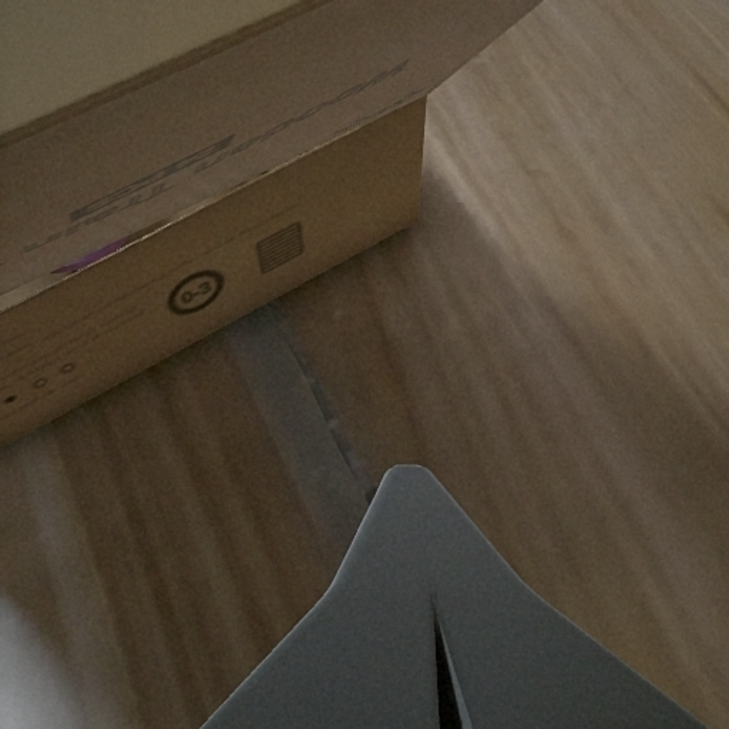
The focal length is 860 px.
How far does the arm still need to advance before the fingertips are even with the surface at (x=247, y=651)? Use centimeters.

8.6 centimeters

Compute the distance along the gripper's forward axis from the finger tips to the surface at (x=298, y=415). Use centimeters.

14.9 centimeters

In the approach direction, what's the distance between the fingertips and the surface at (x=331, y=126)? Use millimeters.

125 millimeters

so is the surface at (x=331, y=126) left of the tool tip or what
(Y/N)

Y

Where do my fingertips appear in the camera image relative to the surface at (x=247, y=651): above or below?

Above

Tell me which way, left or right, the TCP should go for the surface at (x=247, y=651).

Left

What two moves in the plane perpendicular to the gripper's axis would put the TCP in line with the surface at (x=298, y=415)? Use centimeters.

Left: 2.6 centimeters and down: 8.8 centimeters

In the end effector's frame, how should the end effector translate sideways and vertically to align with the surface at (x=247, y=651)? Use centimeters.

Left: 3.8 centimeters and down: 12.5 centimeters

